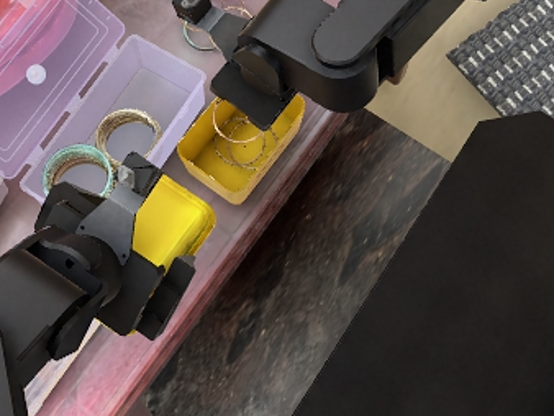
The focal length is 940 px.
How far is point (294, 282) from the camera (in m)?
1.41
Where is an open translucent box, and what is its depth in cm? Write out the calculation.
Pixel: (2, 131)
Edge pixels: (13, 178), (124, 25)
Size in pixels = √((124 − 13)² + (178 − 25)²) = 189 px
Physical size ≈ 19.6 cm
Depth = focal length × physical size ÷ size in pixels = 940 × 19.6 ÷ 189 = 97.5 cm
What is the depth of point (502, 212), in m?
1.22
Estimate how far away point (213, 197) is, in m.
1.01
